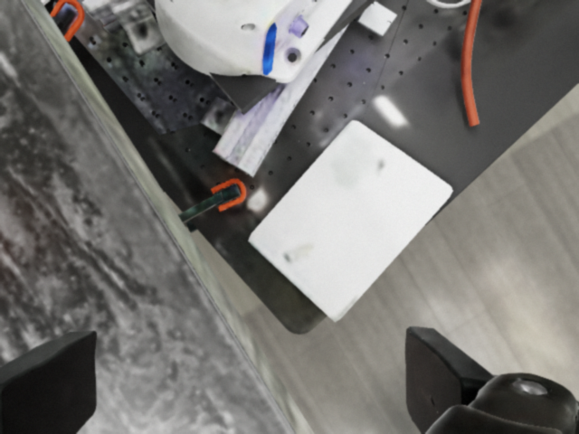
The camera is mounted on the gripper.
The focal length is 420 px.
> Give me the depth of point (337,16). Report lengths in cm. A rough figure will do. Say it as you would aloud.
Forty centimetres.
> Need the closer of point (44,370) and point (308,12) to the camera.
Point (44,370).
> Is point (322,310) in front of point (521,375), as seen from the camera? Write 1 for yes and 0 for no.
0
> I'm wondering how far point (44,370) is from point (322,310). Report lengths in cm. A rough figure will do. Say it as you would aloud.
Forty-one centimetres.
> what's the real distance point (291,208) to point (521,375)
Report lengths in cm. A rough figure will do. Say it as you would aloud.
Forty-one centimetres.
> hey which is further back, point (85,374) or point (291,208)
Point (291,208).
